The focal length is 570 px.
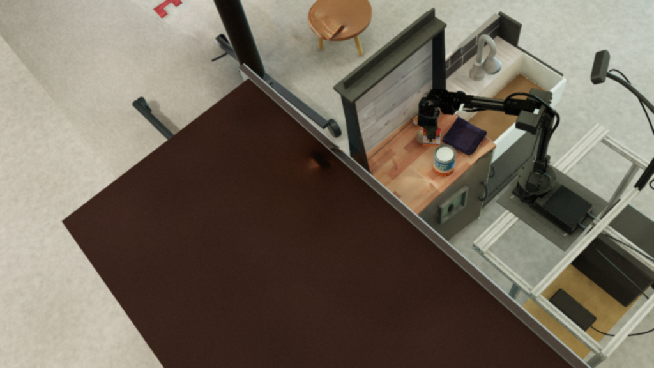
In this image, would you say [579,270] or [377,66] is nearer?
[377,66]

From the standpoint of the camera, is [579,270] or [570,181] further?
[579,270]

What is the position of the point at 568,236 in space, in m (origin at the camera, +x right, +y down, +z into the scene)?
(0.643, 0.141, 1.520)

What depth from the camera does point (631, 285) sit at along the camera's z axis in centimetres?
170.8

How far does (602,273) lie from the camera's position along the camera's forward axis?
1795 mm

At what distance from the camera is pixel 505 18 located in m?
1.88

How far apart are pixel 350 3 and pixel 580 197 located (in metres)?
1.51

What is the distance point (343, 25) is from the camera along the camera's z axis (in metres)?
2.57

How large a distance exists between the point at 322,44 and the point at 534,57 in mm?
1127

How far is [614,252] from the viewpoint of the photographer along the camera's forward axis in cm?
166.3

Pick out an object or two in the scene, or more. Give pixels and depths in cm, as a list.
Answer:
- soup can (444,154): 168.1 cm
- stool (334,18): 259.2 cm
- dark purple towel (469,136): 178.1 cm

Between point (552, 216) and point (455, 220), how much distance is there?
530 millimetres

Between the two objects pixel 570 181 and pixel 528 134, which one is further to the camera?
pixel 528 134

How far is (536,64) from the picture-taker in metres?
1.90

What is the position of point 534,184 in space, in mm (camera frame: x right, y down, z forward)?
(539, 2, 1481)

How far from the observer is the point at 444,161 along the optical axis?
5.477 ft

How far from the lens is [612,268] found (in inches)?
67.91

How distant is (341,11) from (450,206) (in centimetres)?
117.6
